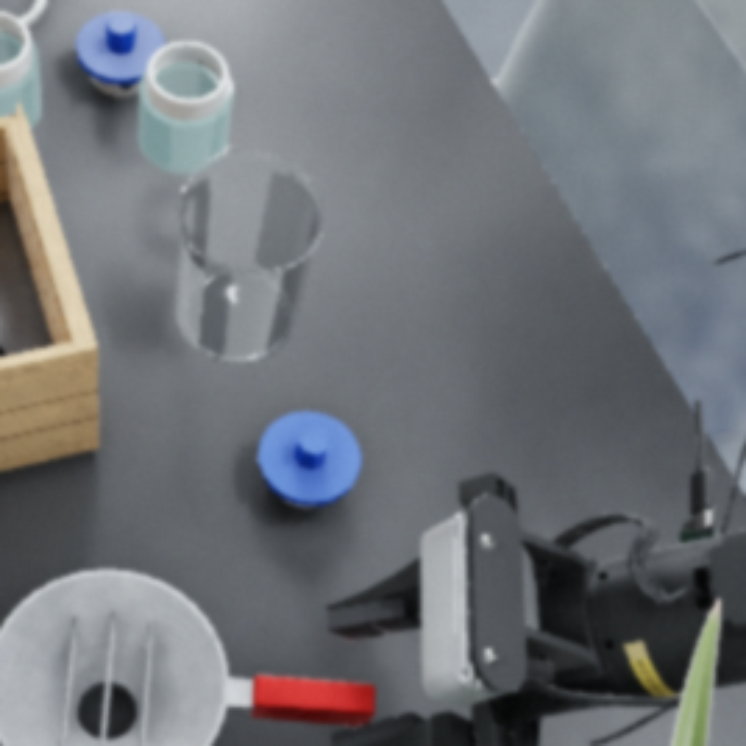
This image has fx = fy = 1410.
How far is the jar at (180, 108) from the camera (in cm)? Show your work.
True span ≈ 5.3 cm
Endpoints: (139, 108), (231, 108)
Span in the image = 231 − 139 = 92 px
Distance from the camera = focal length × true span / span in the image = 1410 × 5.3 / 92 = 81.2 cm
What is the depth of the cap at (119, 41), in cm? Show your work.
True span ≈ 5.0 cm
Endpoints: (95, 86), (135, 14)
Span in the image = √((135 − 95)² + (86 − 14)²) = 82 px
Distance from the camera = focal length × true span / span in the image = 1410 × 5.0 / 82 = 86.0 cm
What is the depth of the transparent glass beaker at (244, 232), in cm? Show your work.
True span ≈ 11.3 cm
Endpoints: (208, 355), (269, 153)
Span in the image = √((269 − 208)² + (355 − 153)²) = 211 px
Distance from the camera = focal length × true span / span in the image = 1410 × 11.3 / 211 = 75.5 cm
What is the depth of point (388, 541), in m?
0.750
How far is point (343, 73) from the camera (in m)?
0.883
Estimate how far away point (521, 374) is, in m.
0.797
